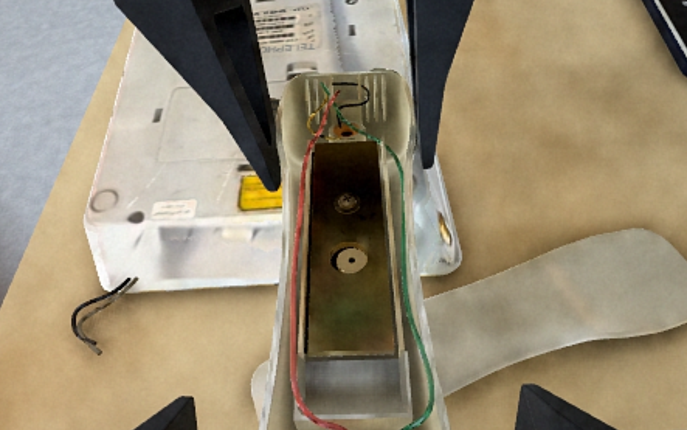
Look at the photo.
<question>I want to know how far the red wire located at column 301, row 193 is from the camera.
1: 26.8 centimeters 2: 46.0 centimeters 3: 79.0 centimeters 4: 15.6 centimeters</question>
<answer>4</answer>
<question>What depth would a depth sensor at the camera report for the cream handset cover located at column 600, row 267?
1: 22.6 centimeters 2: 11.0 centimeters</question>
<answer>1</answer>
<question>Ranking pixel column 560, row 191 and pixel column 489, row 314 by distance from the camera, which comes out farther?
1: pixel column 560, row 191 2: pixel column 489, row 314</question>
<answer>1</answer>
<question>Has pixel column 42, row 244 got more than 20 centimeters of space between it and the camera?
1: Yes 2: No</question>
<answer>1</answer>
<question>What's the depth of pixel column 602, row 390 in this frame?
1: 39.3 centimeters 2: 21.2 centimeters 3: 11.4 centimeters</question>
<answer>2</answer>
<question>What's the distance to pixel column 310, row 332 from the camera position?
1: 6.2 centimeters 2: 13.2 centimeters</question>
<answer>2</answer>
